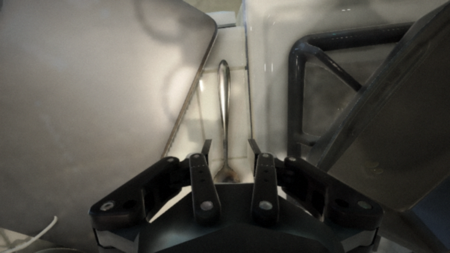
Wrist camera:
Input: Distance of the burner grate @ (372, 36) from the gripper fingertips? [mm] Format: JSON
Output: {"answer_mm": 190}
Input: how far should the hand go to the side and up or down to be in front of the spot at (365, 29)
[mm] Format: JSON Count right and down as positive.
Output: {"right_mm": 142, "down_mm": -118}
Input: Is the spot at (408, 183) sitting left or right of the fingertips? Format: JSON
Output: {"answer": "right"}
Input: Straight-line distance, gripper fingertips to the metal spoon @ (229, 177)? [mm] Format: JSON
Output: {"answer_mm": 69}
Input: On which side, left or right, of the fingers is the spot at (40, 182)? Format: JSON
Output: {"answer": "left"}
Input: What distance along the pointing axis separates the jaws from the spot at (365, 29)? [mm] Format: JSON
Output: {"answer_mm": 35}
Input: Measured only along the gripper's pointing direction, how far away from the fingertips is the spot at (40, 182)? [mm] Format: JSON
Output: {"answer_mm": 16}
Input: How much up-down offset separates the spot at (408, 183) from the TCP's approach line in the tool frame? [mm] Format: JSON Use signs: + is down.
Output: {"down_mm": 61}
